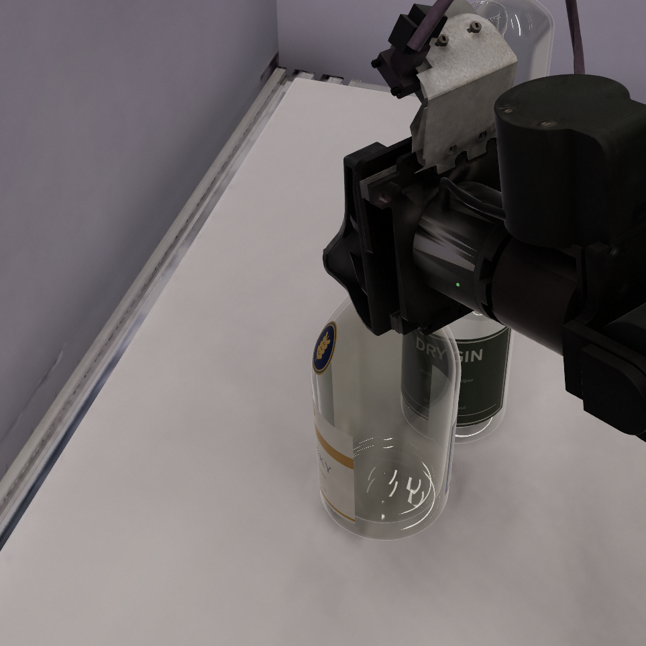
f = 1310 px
(1) Could you tell me how far apart the bottle at pixel (x=373, y=435) and the point at (x=66, y=415) really are, in cm? Answer in JSON.
Solution: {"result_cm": 31.5}
(2) Between the bottle at pixel (x=373, y=435) and the point at (x=492, y=283), what's closest to the camera? Answer in JSON.
Solution: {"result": "point at (x=492, y=283)"}
(3) what depth is the point at (x=244, y=412) at
Measure in cm. Answer in JSON.
Solution: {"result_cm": 94.9}
(4) Please verify whether the lens is less than 60 centimetres from the point at (x=66, y=415). Answer in JSON.
Solution: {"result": false}
(5) Looking from the camera, how much further away is the point at (x=528, y=393) than the point at (x=450, y=214), in cm? Answer in JSON.
Solution: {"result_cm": 32.9}
(6) The point at (x=241, y=457) or the point at (x=642, y=151), which one's closer? Answer in JSON.
Solution: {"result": "point at (x=642, y=151)"}
